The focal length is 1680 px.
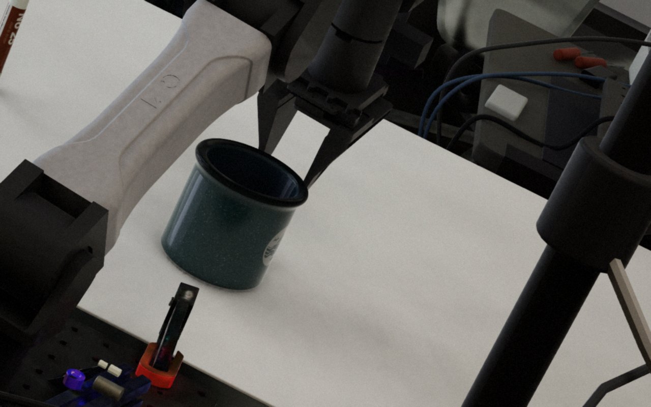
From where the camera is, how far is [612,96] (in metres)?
2.608

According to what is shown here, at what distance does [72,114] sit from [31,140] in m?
0.102

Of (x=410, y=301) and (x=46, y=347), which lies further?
(x=410, y=301)

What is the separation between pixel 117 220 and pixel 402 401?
40.1 cm

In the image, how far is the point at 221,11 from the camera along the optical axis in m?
1.182

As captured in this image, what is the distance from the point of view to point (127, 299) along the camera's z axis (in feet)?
4.420

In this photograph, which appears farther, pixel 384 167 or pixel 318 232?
pixel 384 167

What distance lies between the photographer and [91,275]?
1.072 metres

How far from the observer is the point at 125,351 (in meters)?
1.209

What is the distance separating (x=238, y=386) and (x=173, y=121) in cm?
26.9

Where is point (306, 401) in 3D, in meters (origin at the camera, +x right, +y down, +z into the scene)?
(-0.015, 0.156, 1.328)

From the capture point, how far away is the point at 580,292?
2.309ft

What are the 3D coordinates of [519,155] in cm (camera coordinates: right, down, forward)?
(27.1, -6.7, 235.4)

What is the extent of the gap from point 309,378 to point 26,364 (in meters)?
0.299

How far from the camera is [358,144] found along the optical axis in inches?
75.43

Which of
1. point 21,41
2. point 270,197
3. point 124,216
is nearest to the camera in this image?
point 124,216

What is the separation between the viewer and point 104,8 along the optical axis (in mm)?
1948
